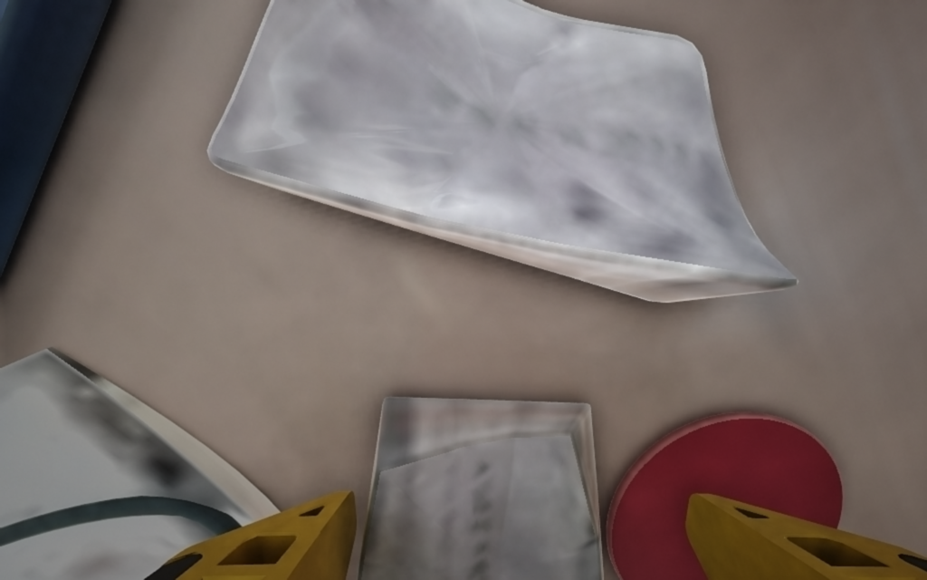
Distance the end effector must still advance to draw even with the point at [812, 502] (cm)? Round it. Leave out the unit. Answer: 2
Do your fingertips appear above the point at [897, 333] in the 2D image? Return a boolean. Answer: False
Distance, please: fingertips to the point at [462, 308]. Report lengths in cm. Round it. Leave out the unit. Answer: 6
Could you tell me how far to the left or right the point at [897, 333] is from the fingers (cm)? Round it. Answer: 13 to the right
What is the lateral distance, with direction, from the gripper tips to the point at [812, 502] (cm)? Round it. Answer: 11 to the right
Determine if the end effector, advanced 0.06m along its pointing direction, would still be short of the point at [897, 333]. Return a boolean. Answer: False
